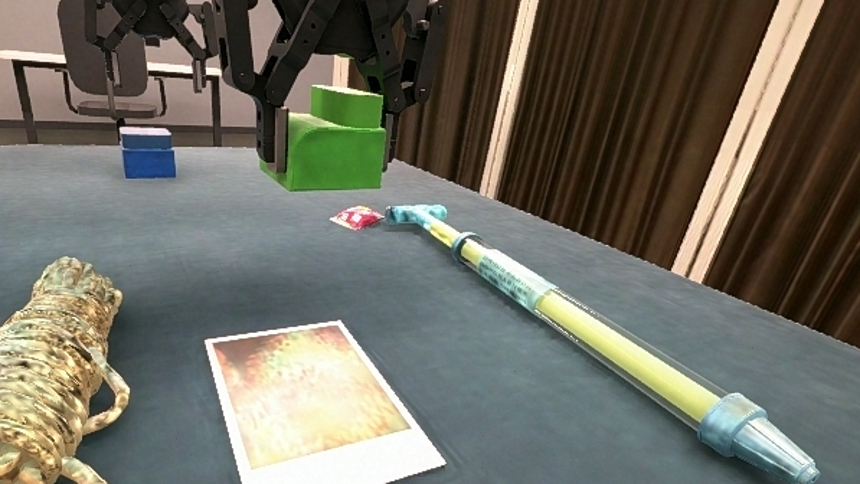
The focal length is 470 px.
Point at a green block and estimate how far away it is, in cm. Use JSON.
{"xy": [334, 133], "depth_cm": 27.9}
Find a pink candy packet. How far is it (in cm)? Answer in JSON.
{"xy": [349, 221], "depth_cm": 53.8}
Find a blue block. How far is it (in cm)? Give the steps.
Pixel: (150, 147)
Endpoints: (147, 128), (147, 178)
Apparent size = 178 - 128 = 50 px
True size ≈ 6.8 cm
Depth = focal length × true size / apparent size = 470 × 6.8 / 50 = 63.9 cm
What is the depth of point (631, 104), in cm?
92.4
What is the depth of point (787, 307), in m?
0.794
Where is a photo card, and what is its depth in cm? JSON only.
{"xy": [307, 445], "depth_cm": 22.3}
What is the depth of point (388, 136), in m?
0.304
